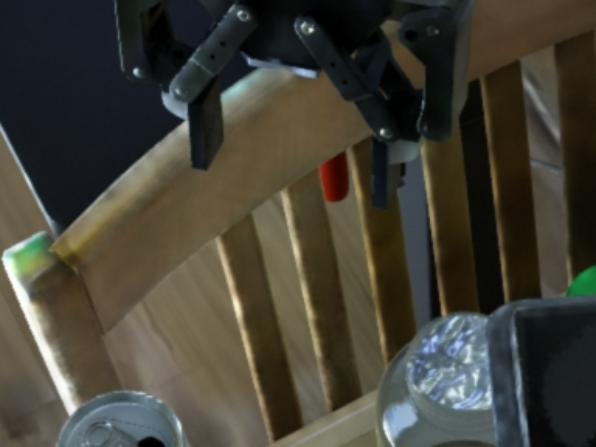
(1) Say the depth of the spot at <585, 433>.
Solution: 60.1 centimeters
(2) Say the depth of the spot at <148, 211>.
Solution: 90.0 centimeters
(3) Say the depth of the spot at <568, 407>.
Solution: 58.7 centimeters
